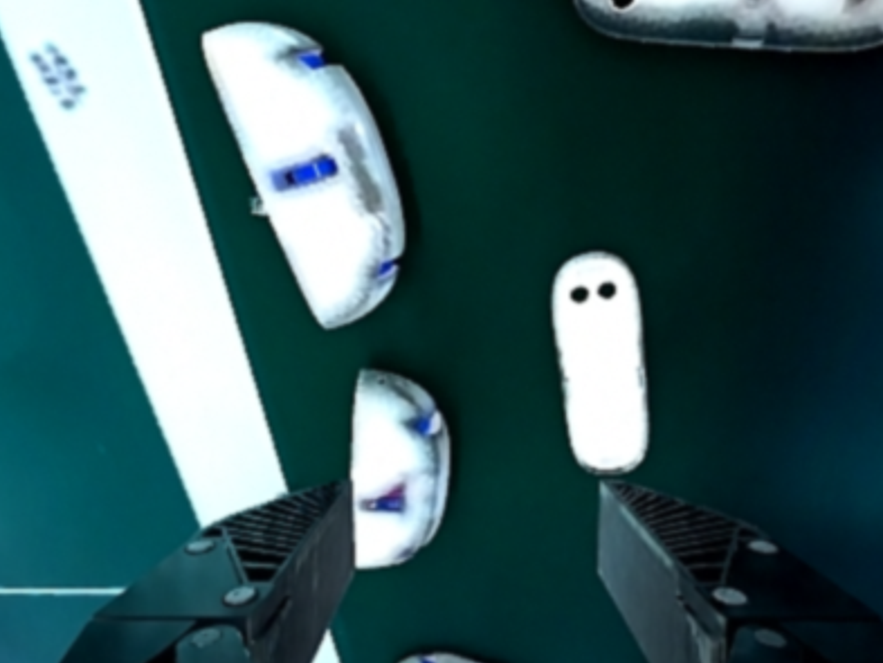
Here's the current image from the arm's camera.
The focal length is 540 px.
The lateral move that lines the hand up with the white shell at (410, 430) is 24 millimeters to the left.
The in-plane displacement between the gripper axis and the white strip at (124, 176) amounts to 129 millimeters to the left and 111 millimeters up.
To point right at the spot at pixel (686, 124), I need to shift 69 millimeters to the right and 121 millimeters up.
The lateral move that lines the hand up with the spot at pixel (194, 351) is 119 millimeters to the left.
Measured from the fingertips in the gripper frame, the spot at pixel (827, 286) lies 129 millimeters to the right, 70 millimeters up and 41 millimeters forward.
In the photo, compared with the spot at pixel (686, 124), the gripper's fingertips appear lower.
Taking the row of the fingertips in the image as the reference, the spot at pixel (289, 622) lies below it.
